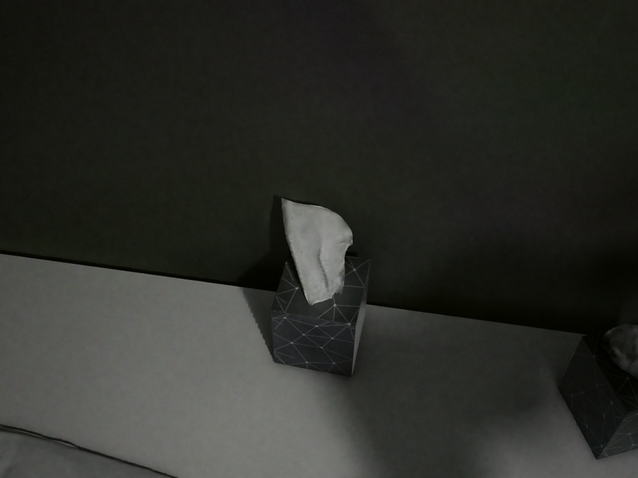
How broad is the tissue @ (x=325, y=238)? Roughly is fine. 8 cm
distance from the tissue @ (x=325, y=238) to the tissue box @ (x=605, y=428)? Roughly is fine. 41 cm
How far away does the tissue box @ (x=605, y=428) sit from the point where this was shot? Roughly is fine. 94 cm
